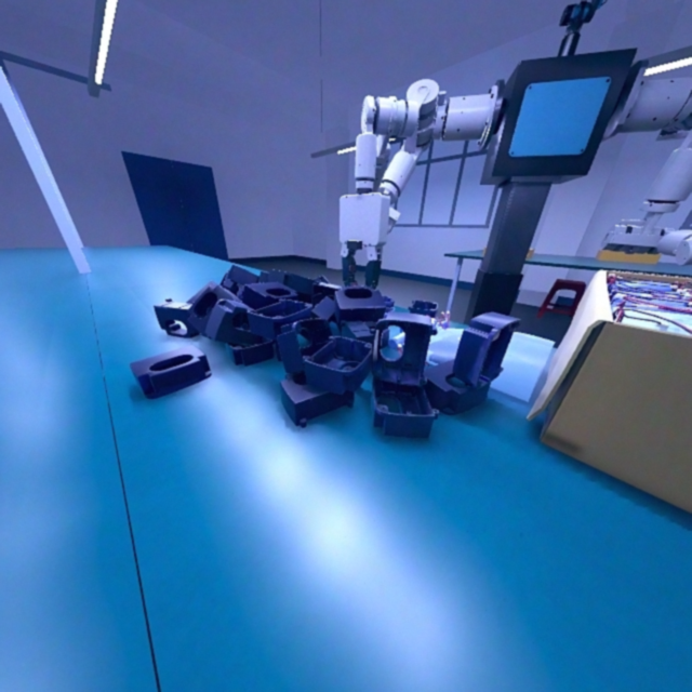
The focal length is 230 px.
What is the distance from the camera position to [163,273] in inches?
40.08

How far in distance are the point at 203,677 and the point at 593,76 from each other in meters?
1.33

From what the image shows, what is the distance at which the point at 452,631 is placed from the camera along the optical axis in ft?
0.41

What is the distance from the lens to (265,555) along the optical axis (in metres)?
0.15

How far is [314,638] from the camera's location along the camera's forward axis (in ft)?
0.40

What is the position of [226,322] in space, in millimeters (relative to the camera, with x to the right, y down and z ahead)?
(-169, -33, 332)

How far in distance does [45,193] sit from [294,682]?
1.45m

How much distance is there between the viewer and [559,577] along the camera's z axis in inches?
5.73

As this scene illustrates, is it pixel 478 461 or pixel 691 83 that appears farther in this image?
pixel 691 83

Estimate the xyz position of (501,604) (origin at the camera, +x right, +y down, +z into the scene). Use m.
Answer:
(0.089, 0.148, 0.134)

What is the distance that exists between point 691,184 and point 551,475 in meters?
1.17

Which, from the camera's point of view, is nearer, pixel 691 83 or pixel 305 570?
pixel 305 570

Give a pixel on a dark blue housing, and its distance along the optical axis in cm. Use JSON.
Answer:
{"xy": [475, 367], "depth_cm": 24.8}

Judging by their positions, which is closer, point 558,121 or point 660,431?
point 660,431

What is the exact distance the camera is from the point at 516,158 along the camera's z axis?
780mm

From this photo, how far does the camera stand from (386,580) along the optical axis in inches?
5.61

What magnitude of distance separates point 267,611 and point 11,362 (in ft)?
1.69

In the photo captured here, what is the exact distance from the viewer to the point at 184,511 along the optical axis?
0.568 ft
